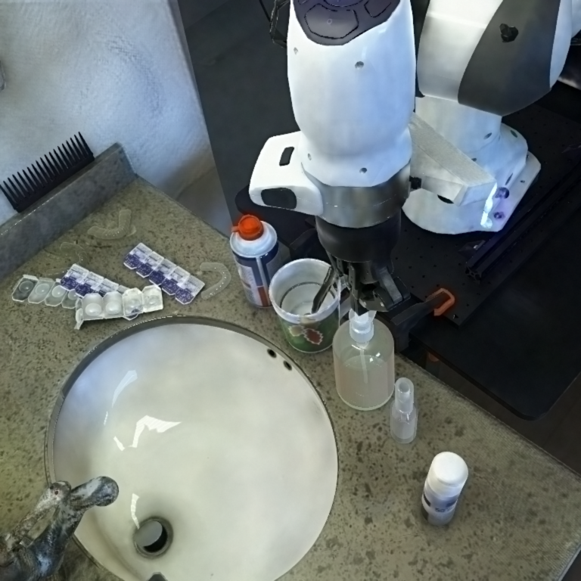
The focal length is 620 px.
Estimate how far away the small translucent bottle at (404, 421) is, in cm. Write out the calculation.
Physical size ≈ 3.2 cm
Opposite edges: (390, 421), (416, 421)
Size in the image = 416 − 390 = 26 px
Depth = focal length × physical size / size in the image = 620 × 3.2 / 26 = 76.3 cm
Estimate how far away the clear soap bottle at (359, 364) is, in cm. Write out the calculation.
Physical size ≈ 7.1 cm
Opposite edges: (334, 365), (394, 363)
Size in the image = √((394 − 334)² + (365 − 363)²) = 60 px
Depth = focal length × physical size / size in the image = 620 × 7.1 / 60 = 73.4 cm
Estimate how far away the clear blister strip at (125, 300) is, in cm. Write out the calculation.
Physical size ≈ 12.9 cm
Opposite edges: (75, 313), (161, 292)
Size in the image = √((161 − 75)² + (313 − 292)²) = 89 px
Depth = focal length × physical size / size in the image = 620 × 12.9 / 89 = 89.9 cm
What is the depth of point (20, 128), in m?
0.917
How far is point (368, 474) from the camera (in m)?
0.754
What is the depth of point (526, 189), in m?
0.921
